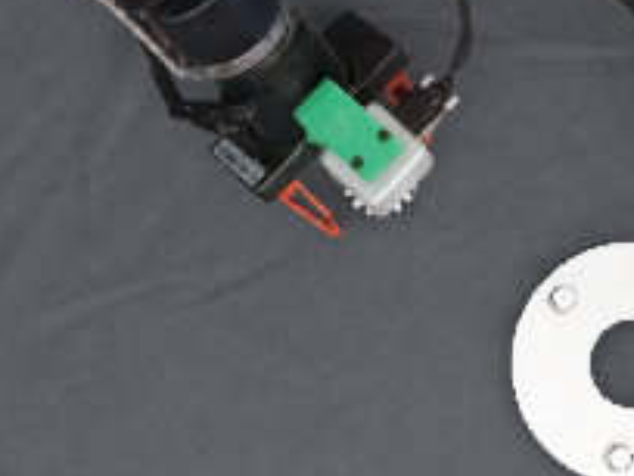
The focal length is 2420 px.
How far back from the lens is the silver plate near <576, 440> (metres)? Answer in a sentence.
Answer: The estimated depth of the silver plate near <576, 440> from the camera is 1.35 m.
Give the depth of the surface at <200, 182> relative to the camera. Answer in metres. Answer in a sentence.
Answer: From where the picture was taken, the surface at <200, 182> is about 1.38 m away.
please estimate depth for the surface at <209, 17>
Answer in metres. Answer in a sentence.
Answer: The surface at <209, 17> has a depth from the camera of 1.18 m.
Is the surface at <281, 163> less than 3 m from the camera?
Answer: Yep.
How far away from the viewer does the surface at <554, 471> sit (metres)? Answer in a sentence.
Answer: The photo places the surface at <554, 471> at a depth of 1.36 m.
